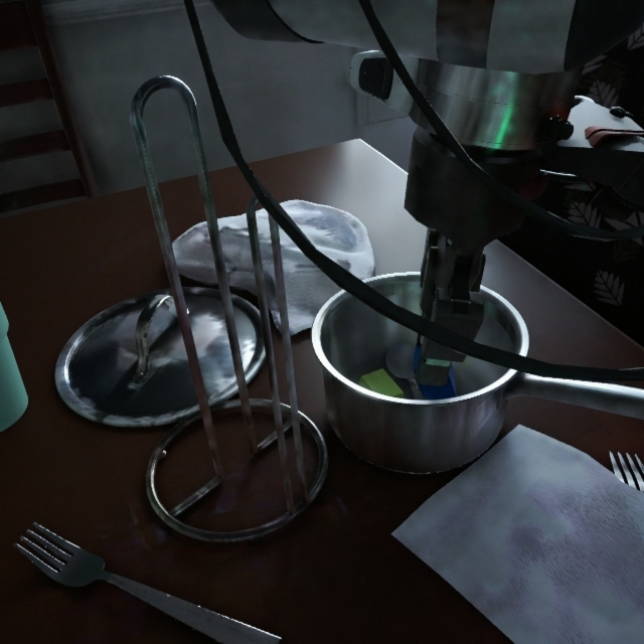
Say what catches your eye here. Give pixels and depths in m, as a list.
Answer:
- chair (16,16): 1.132 m
- metal paper towel holder (178,299): 0.361 m

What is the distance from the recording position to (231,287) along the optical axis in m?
0.654

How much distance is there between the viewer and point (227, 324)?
40.1 cm

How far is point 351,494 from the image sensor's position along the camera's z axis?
444 millimetres

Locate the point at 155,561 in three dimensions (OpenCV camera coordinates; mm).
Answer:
(-108, 155, 410)

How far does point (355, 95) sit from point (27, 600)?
134.8 cm

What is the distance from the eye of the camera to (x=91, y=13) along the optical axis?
1.205 meters

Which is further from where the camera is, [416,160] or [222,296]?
[222,296]

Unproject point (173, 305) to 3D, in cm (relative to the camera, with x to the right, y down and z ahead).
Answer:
(-13.8, -1.5, 58.7)

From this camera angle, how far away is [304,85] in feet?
4.755

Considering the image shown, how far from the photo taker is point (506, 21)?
216 millimetres

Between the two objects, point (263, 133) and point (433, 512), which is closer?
point (433, 512)

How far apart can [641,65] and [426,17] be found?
499mm

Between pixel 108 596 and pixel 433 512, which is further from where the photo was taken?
pixel 433 512

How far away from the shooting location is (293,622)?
37.3cm

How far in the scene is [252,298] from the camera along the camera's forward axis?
2.125 feet

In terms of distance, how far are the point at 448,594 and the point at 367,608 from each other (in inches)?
1.94

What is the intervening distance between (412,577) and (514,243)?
43.3cm
